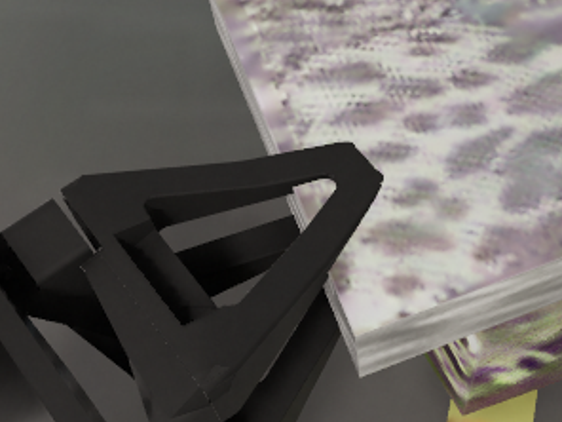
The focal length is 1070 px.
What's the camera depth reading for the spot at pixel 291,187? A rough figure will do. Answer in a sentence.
In this image, the depth of the spot at pixel 291,187 is roughly 28 cm.
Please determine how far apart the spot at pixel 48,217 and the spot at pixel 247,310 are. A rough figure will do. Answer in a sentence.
The spot at pixel 247,310 lies at a distance from the spot at pixel 48,217 of about 5 cm.
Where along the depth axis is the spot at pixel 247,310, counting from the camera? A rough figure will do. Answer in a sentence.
The spot at pixel 247,310 appears at a camera distance of 25 cm.
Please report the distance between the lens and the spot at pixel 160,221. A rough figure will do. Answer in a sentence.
The range from the camera to the spot at pixel 160,221 is 27 cm.
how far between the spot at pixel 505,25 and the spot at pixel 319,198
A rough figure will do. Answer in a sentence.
The straight-line distance between the spot at pixel 505,25 and the spot at pixel 319,198 is 7 cm.
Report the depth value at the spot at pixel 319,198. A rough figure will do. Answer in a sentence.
The camera is separated from the spot at pixel 319,198 by 27 cm.
